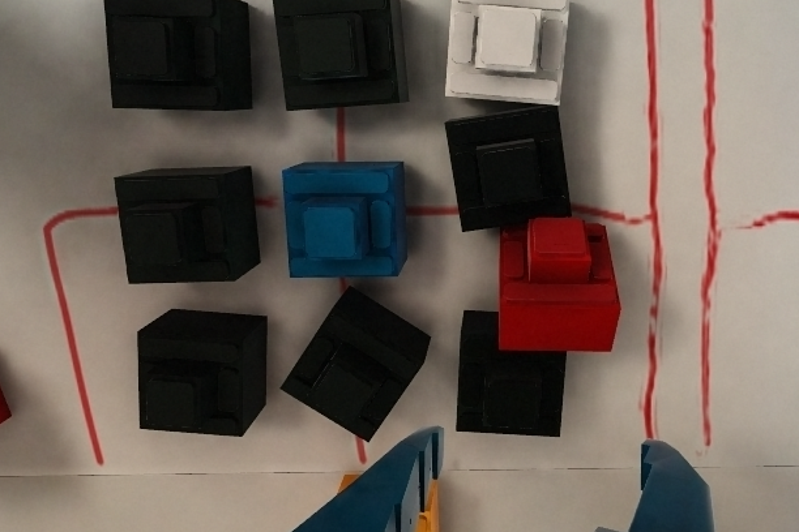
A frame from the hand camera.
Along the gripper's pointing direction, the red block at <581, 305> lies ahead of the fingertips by 0.015 metres.
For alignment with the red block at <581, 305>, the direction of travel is right.
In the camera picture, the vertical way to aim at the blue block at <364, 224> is up.
